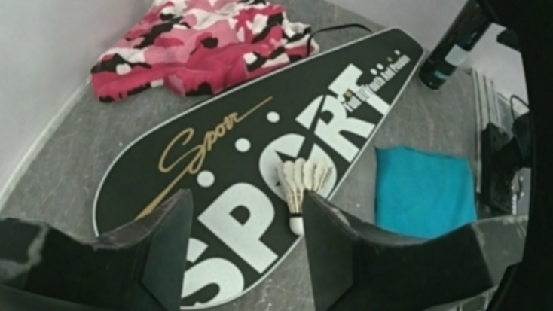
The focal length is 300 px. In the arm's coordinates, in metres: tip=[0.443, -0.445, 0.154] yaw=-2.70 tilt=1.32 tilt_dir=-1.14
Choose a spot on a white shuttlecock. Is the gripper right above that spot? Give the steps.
White shuttlecock: pixel (288, 175)
Where the gripper would land: (231, 249)
Offset right in the image ~ 0.059 m
Offset up in the image ~ 0.075 m
Image right, in the arm's axes = (cos(yaw), sin(yaw)) = (cos(-2.70), sin(-2.70)) = (-0.904, -0.427)
Image up, in the arm's axes = (-sin(yaw), cos(yaw)) = (0.427, -0.904)
Move = offset right * image right + offset up * image up = 0.059 * (-0.904, -0.427) + 0.075 * (0.427, -0.904) = (-0.021, -0.093) m
Target = tip + move = (0.443, -0.445) + (-0.021, -0.093) = (0.422, -0.538) m
Distance to move = sqrt((-0.021)**2 + (-0.093)**2) = 0.095 m
Lined up (within 0.02 m)? 0.095 >= 0.02, so no
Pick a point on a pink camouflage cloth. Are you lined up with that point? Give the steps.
Pink camouflage cloth: pixel (183, 27)
Where the gripper would land: (231, 249)
Offset right in the image ~ -0.095 m
Offset up in the image ~ 0.370 m
Image right, in the arm's axes = (cos(yaw), sin(yaw)) = (cos(-2.70), sin(-2.70)) = (-0.904, -0.427)
Image up, in the arm's axes = (-sin(yaw), cos(yaw)) = (0.427, -0.904)
Move = offset right * image right + offset up * image up = -0.095 * (-0.904, -0.427) + 0.370 * (0.427, -0.904) = (0.244, -0.294) m
Target = tip + move = (0.443, -0.445) + (0.244, -0.294) = (0.687, -0.739) m
Distance to move = sqrt(0.244**2 + (-0.294)**2) = 0.382 m
Lined up (within 0.02 m)? 0.382 >= 0.02, so no
